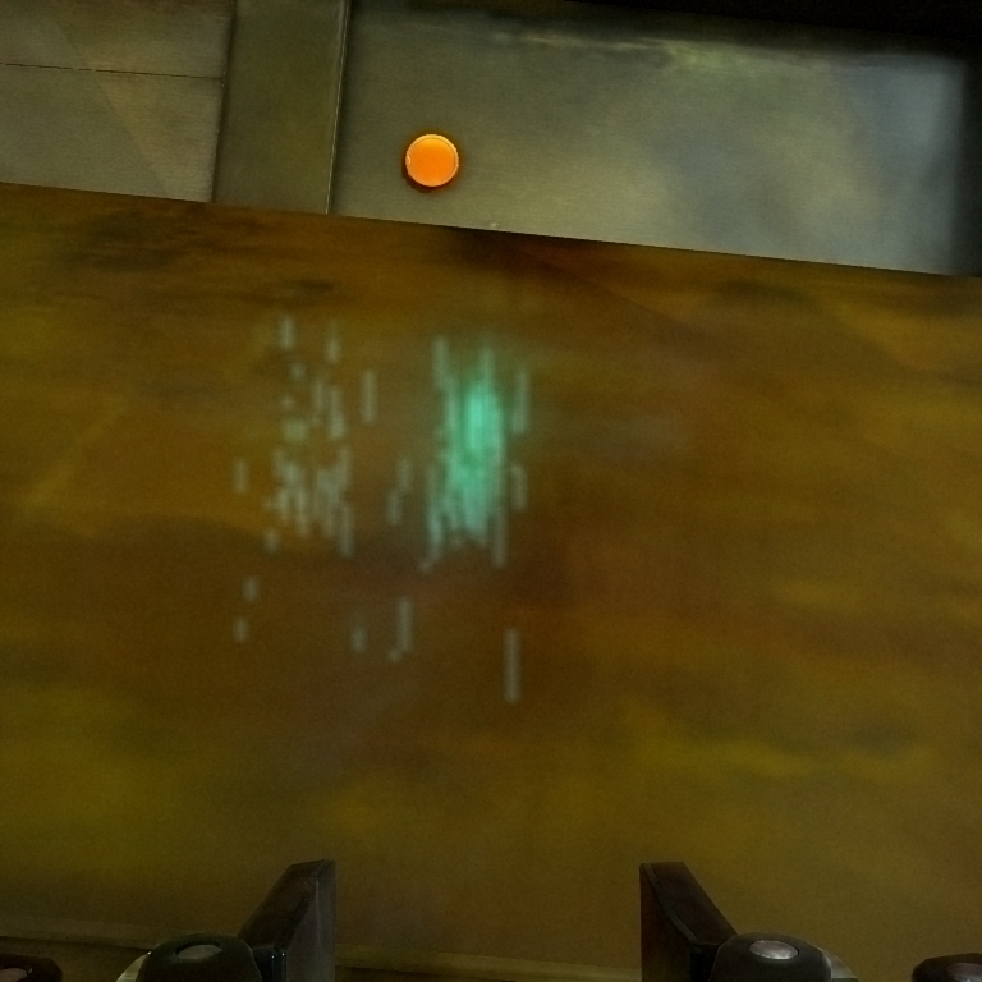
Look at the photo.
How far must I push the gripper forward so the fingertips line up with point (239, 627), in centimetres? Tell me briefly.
11.1 cm forward.

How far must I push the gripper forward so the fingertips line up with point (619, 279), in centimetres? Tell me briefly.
25.5 cm forward.

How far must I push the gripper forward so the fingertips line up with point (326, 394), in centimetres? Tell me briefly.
18.3 cm forward.

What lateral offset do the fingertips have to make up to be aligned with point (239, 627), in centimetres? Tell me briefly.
6.8 cm to the left, approximately.

